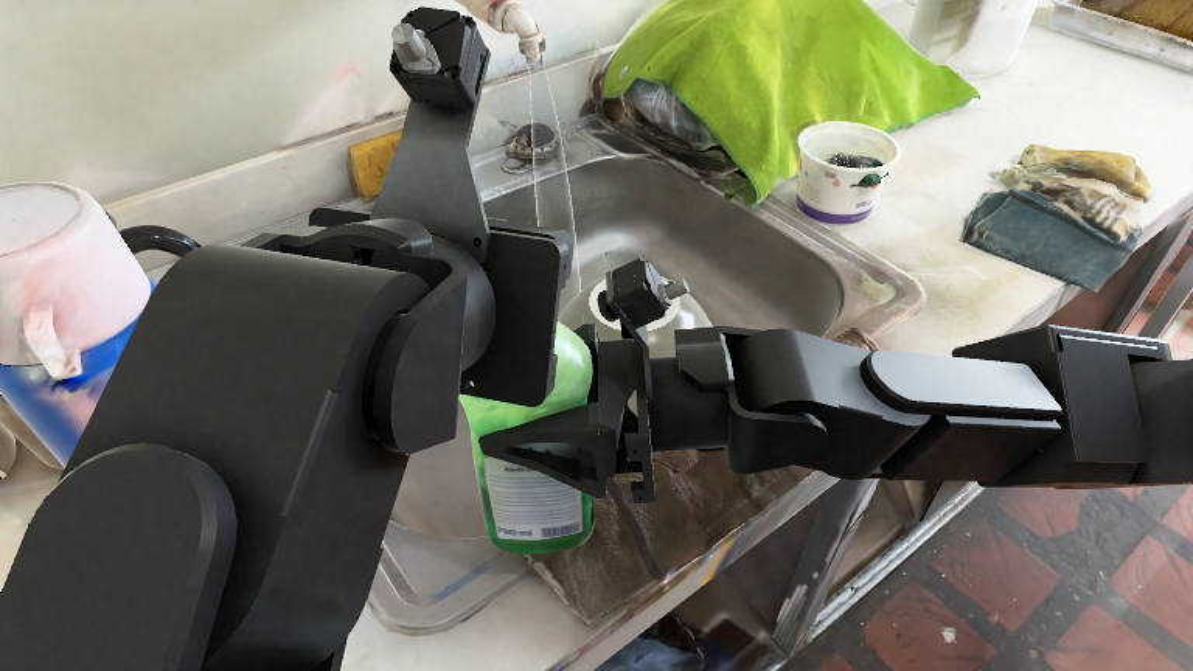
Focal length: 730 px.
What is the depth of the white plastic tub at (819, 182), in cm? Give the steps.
Actual size ≈ 9.8 cm
Edge pixels: (798, 171), (886, 176)
Apparent size = √((886 − 798)² + (176 − 171)²) = 88 px
Distance = focal length × actual size / apparent size = 730 × 9.8 / 88 = 81.3 cm
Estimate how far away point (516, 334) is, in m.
0.28
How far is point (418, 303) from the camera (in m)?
0.20
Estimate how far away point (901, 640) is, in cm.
149.5
